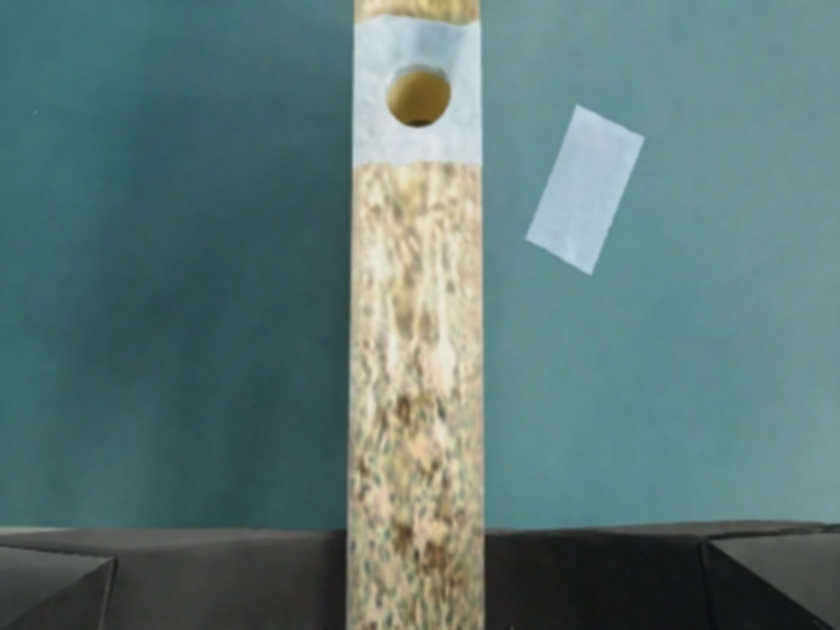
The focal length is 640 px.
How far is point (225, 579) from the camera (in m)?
0.045
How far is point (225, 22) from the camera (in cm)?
15.0
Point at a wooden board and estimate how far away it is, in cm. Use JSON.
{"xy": [415, 440], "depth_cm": 7.3}
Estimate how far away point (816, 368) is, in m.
0.145
